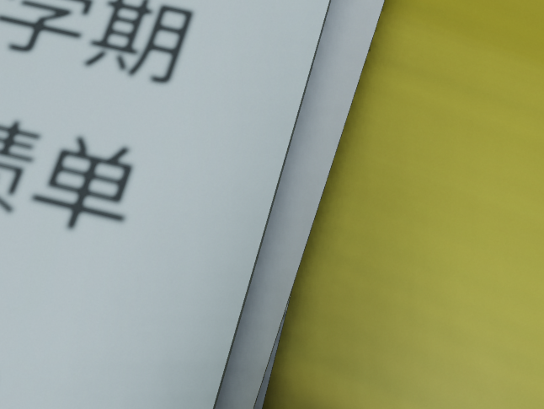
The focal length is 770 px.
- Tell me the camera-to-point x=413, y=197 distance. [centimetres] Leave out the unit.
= 12.3
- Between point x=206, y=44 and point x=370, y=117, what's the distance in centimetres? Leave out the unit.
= 3.0
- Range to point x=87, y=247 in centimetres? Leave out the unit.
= 11.1
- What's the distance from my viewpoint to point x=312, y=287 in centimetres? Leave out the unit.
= 11.7
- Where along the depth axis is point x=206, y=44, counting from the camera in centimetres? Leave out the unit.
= 12.4
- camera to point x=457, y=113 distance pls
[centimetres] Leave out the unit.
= 12.9
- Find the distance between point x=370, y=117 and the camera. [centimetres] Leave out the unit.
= 12.9
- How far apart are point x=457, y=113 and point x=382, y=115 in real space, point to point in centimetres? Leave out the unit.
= 1.3
